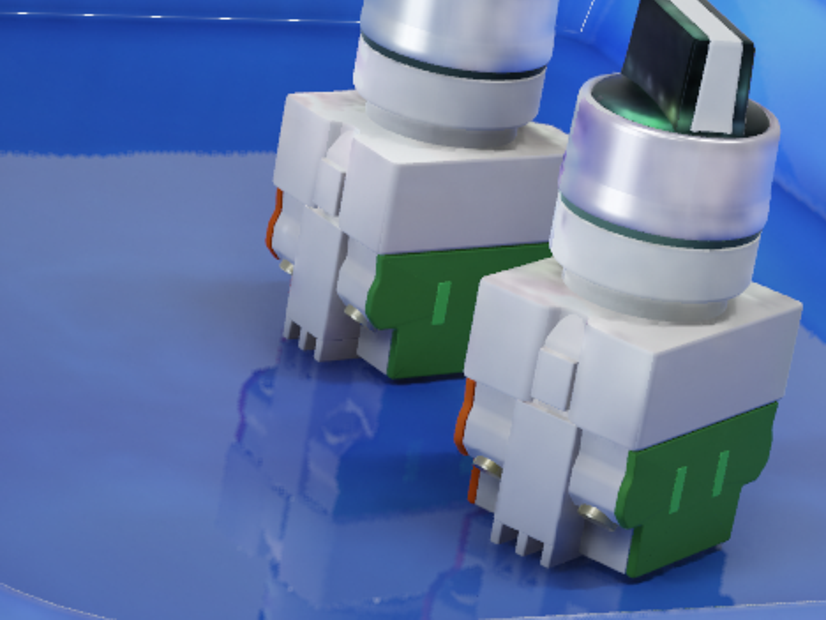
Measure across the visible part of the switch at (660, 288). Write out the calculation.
Actual size ≈ 3.7 cm
Opposite edges: (534, 262), (801, 318)
Apparent size = √((801 - 534)² + (318 - 262)²) = 273 px
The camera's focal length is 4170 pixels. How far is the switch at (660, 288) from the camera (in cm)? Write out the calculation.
Distance = focal length × actual size / apparent size = 4170 × 3.7 / 273 = 56.5 cm
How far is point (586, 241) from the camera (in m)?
0.554
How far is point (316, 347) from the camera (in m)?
0.615
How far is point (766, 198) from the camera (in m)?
0.558
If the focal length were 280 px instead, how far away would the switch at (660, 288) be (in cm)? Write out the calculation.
Distance = focal length × actual size / apparent size = 280 × 3.7 / 273 = 3.8 cm
